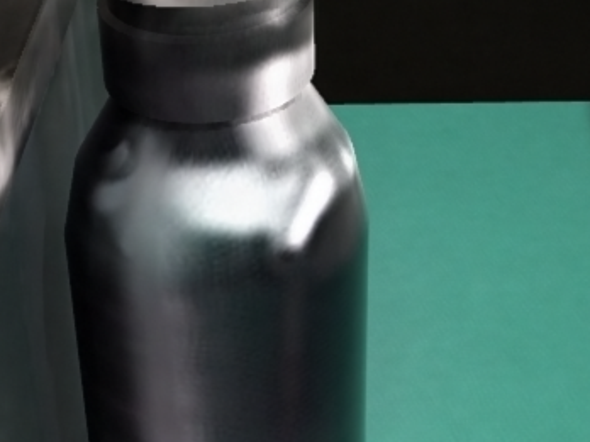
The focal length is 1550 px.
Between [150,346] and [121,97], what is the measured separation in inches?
2.29

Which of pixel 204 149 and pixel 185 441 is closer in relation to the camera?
pixel 204 149

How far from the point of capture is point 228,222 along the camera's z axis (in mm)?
339

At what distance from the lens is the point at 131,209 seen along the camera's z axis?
1.126ft

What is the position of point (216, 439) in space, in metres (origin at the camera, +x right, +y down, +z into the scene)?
(-0.019, 0.052, 0.367)

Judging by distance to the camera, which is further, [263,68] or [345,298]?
[345,298]

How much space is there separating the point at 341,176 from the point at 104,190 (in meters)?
0.054

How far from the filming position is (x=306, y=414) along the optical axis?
1.218ft

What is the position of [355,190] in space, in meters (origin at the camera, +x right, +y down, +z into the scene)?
(0.014, -0.007, 0.362)

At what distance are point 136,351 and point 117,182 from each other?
0.134 feet

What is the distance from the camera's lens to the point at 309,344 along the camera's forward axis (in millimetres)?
361

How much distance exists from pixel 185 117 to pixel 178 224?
2.4 centimetres

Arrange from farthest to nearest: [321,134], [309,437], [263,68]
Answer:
1. [309,437]
2. [321,134]
3. [263,68]

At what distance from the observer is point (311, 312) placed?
1.167 feet

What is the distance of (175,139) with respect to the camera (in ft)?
1.111

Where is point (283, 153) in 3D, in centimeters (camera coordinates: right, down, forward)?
(-0.2, -1.5, 34.3)

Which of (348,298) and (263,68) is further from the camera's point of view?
(348,298)

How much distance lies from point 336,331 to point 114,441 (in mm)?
63

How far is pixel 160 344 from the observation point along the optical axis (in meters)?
0.353

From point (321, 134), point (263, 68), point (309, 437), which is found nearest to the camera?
point (263, 68)

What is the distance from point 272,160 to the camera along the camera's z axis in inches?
13.45

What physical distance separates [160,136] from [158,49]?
2.2cm

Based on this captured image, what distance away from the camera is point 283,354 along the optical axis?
358 mm
